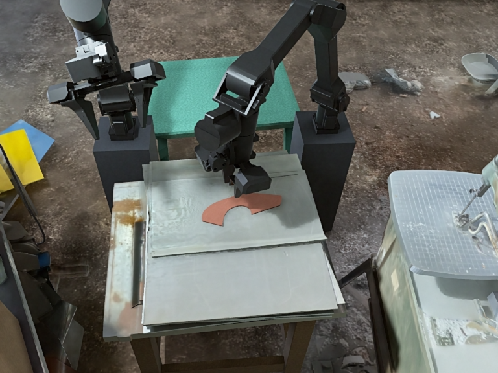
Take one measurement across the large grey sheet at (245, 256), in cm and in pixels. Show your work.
Real size ~ 34.8 cm
Endpoints: (147, 265), (322, 250)
Size in the image = sqrt((322 - 147)**2 + (265 - 250)**2) = 176 px
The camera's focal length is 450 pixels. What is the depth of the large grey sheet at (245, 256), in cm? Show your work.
Depth = focal length * real size / size in the image = 450 * 34.8 / 176 = 89.0 cm
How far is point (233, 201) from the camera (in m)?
0.983
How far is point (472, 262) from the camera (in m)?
0.850
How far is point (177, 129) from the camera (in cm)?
134.1
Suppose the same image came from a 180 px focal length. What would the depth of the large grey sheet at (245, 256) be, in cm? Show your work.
Depth = focal length * real size / size in the image = 180 * 34.8 / 176 = 35.6 cm
